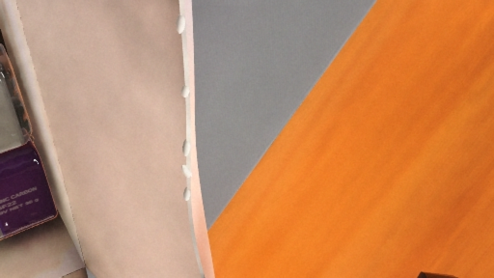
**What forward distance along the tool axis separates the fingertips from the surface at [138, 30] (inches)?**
roughly 0.9 in

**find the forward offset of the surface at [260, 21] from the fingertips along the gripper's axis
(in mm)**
roughly 125 mm

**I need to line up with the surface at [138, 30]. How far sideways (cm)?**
2.0 cm to the left

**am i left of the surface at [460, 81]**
yes

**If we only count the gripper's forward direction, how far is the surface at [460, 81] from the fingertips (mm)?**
roughly 191 mm

